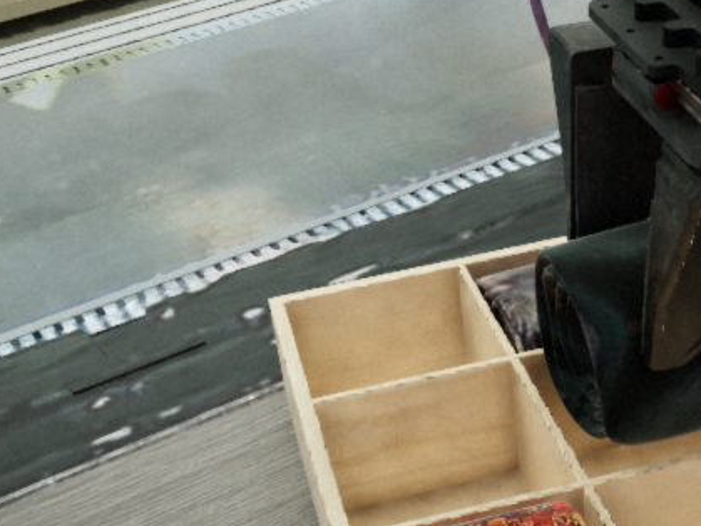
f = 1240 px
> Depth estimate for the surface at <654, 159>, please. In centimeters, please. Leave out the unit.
41
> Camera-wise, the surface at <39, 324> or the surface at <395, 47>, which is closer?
surface at <39, 324>
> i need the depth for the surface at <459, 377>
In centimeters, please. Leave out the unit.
45
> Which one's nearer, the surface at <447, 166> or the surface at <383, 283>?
surface at <383, 283>
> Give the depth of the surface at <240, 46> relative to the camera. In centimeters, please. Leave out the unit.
96
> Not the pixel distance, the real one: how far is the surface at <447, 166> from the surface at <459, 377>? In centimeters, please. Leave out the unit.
29
